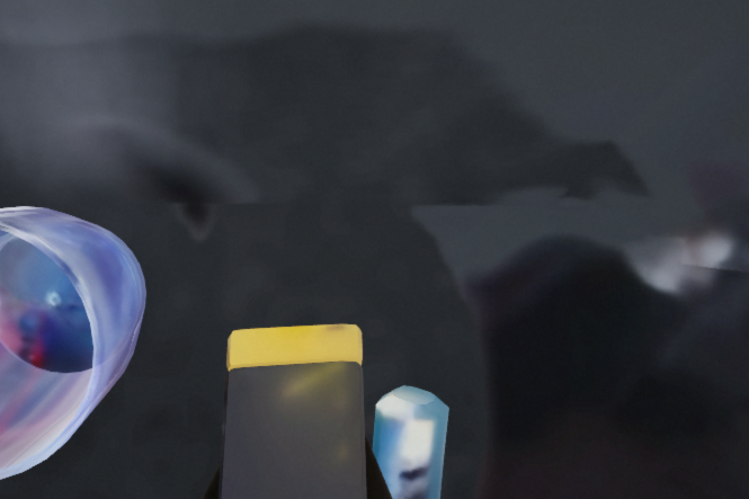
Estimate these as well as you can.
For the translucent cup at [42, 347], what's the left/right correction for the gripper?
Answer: Left: 0.094 meters.
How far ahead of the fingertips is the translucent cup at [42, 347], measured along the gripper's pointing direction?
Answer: 0.074 meters.
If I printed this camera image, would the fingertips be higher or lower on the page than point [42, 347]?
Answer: Lower.
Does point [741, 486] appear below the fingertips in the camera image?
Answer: Yes.
